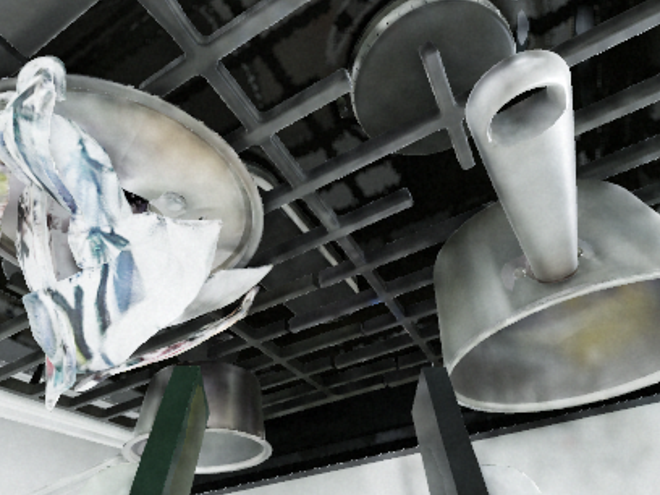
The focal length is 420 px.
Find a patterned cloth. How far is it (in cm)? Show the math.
Pixel: (88, 277)
Opposite edges: (16, 85), (171, 356)
Size in pixels = sqrt((171 - 16)**2 + (356 - 85)**2) = 312 px
Physical size ~ 15.8 cm
Distance from the camera = focal length * physical size / size in pixels = 420 * 15.8 / 312 = 21.3 cm
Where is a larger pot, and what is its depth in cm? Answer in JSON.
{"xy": [558, 270], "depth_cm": 21.7}
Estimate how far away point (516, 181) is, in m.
0.15
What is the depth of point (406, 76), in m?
0.26
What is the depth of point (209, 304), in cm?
29.7
